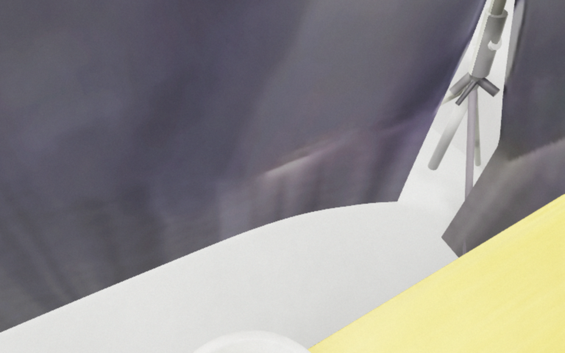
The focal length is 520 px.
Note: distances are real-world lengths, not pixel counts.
distance from the spot at (279, 352) to the spot at (250, 340)? Answer: 0.3 in
Please compute the straight-line distance between the spot at (268, 348) and the spot at (218, 348). Answer: 0.4 in
What is the distance between the camera and the spot at (268, 348)? Answer: 4.2 in
Distance of the spot at (223, 338) from camera < 2 in? True or false? Answer: false
How far is the spot at (279, 352) from me, looking through this camera? Answer: 4.2 in
How far away from the viewer does the spot at (260, 351) sit? Answer: 4.3 in
From the camera, how far is the spot at (250, 340)? Answer: 4.1 in
camera to the spot at (286, 347) distance pls Answer: 4.1 in
